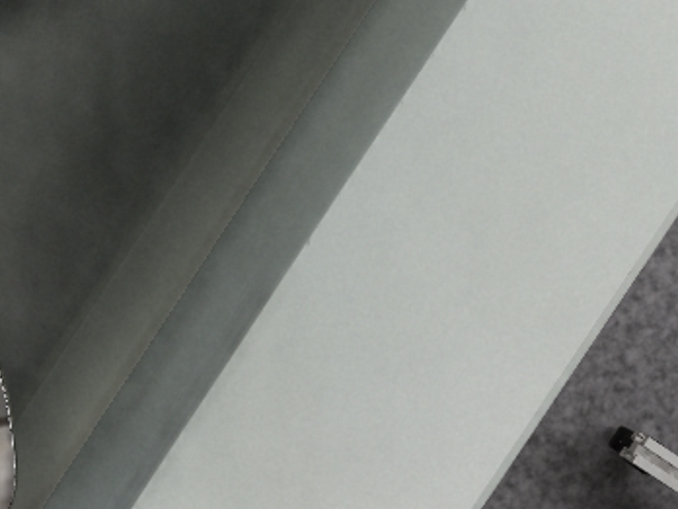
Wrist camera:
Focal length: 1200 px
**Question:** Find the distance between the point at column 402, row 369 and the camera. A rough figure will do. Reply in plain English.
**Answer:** It's 8 inches away.

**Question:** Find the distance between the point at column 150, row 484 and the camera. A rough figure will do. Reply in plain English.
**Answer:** It's 7 inches away.

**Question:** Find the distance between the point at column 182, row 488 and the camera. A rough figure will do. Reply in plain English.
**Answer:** It's 7 inches away.

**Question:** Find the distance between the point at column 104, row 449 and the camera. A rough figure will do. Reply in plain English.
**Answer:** It's 7 inches away.

